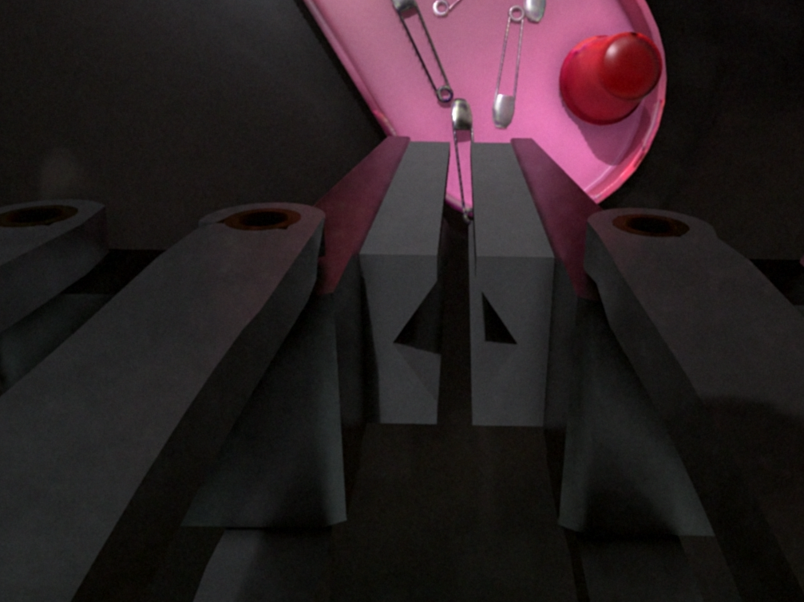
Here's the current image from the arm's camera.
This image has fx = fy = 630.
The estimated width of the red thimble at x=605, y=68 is 2.4 centimetres.
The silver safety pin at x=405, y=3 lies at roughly 14.1 centimetres from the camera.
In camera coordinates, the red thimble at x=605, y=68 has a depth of 12.9 centimetres.
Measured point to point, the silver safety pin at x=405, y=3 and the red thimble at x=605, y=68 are 4.7 centimetres apart.
